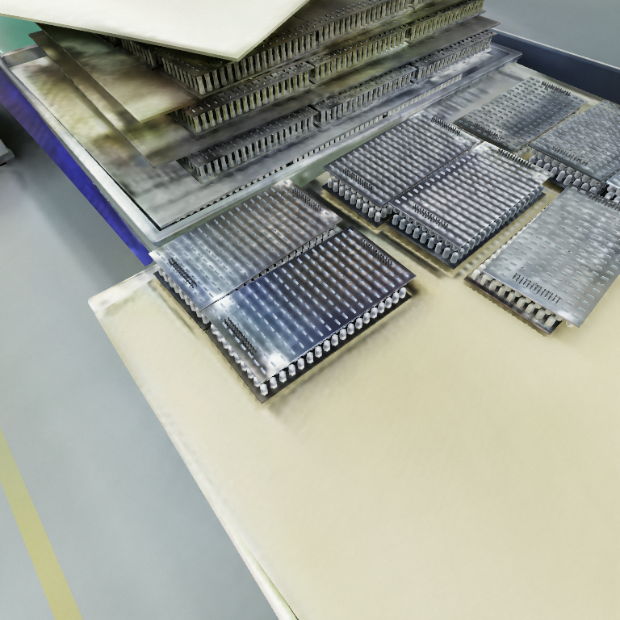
Distance of the rectangular module at (560,276) from camera < 0.15 metres? Answer in JSON.
Answer: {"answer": false}
Is it the case that the spot at pixel (71,83) is closer to the camera than the spot at pixel (135,581)? Answer in JSON.
Answer: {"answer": true}
What's the distance from my viewpoint to the spot at pixel (337,75) in m? Round it. Answer in JSON.
Answer: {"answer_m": 0.43}
What's farther from the viewpoint: the spot at pixel (387,128) or the spot at pixel (444,480)? Answer in JSON.
Answer: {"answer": "spot at pixel (387,128)"}
Compare the depth of the spot at pixel (72,235) and the spot at pixel (493,180); which is closer to the camera? Answer in JSON.
Answer: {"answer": "spot at pixel (493,180)"}
